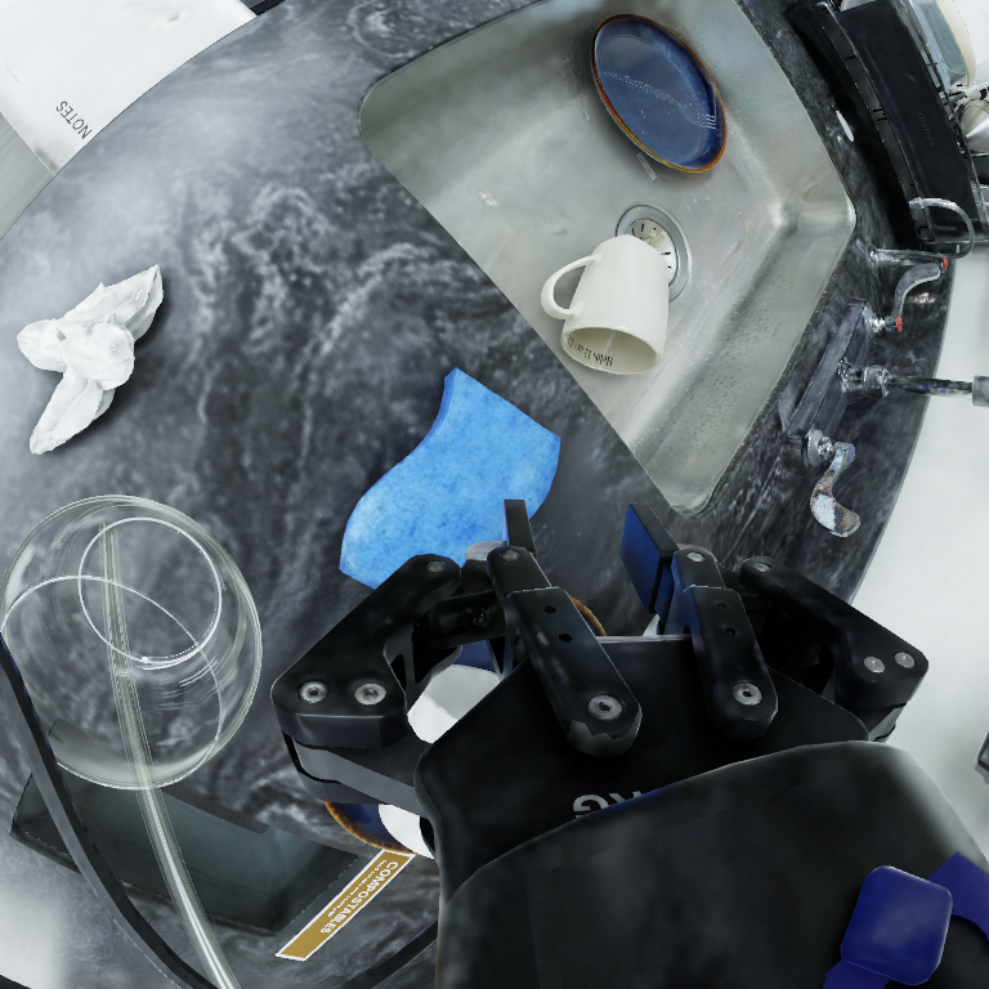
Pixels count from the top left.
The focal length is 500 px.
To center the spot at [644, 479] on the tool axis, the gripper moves 8.3 centimetres to the right and 4.6 centimetres down.
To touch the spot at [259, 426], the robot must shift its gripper 14.3 centimetres to the left, 2.0 centimetres up and 7.2 centimetres forward.
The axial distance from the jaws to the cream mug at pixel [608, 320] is 25.5 centimetres.
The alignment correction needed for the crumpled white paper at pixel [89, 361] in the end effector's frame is 19.8 centimetres to the left and 6.8 centimetres up.
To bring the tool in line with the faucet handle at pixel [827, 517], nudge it right.
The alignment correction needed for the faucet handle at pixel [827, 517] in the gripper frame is 24.4 centimetres to the right and 7.1 centimetres down.
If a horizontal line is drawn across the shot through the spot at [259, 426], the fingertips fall below it.
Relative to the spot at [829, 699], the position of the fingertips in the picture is higher.
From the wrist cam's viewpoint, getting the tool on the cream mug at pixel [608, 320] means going up.
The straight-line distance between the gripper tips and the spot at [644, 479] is 19.4 centimetres.
